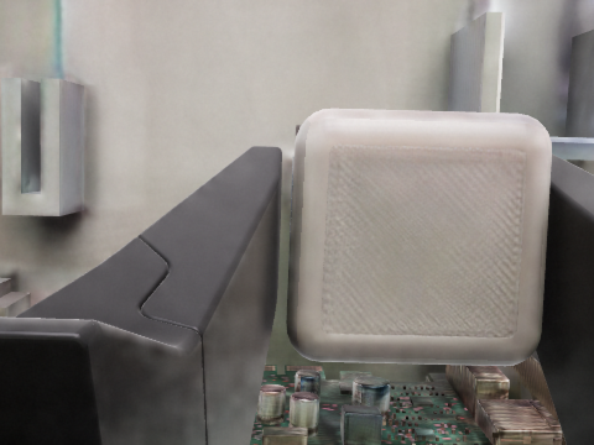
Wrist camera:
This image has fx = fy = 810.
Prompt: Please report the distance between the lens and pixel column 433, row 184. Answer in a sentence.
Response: Measured from the camera, pixel column 433, row 184 is 9.0cm away.

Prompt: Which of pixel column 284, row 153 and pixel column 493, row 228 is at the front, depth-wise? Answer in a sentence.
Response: Between pixel column 284, row 153 and pixel column 493, row 228, the one that comes first in depth is pixel column 493, row 228.

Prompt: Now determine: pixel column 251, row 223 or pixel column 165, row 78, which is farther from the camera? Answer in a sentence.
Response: Depth comparison of pixel column 251, row 223 and pixel column 165, row 78: the farther is pixel column 165, row 78.

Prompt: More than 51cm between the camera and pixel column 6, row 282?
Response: nope

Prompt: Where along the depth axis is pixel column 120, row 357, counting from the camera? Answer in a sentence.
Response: The camera's distance to pixel column 120, row 357 comes out to 4.2cm.

